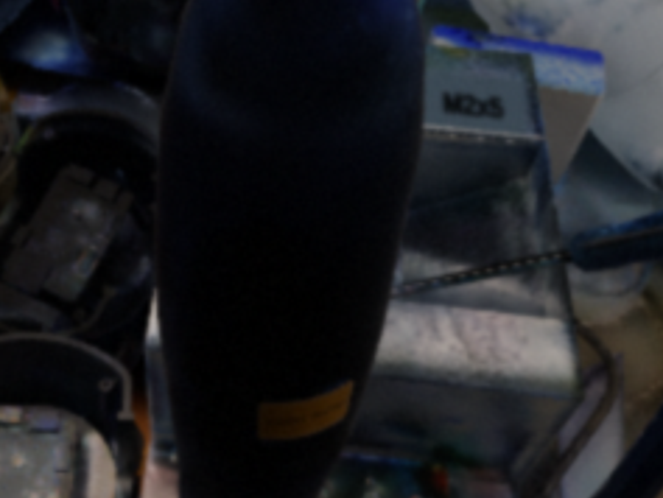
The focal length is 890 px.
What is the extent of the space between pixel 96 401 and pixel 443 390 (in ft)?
0.47

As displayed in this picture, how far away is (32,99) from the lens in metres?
0.47

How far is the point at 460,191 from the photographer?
13.43 inches

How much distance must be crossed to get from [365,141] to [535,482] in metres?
0.33

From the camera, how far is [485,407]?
26.8cm

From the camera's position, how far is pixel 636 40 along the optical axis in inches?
16.94

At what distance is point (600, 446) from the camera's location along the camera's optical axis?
0.41 metres

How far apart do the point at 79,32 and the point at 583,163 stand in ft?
0.89

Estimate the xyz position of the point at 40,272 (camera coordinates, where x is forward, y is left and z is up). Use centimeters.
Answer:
(35.8, 12.1, -1.0)

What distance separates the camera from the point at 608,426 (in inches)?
16.52

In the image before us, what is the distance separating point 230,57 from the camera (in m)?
0.10

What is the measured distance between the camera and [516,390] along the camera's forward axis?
0.26 m

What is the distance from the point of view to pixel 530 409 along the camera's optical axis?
267mm

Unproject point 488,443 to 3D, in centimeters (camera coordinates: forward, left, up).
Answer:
(28.7, -4.7, -5.9)

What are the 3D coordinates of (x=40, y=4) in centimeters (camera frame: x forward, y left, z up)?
(54.3, 18.6, 15.7)
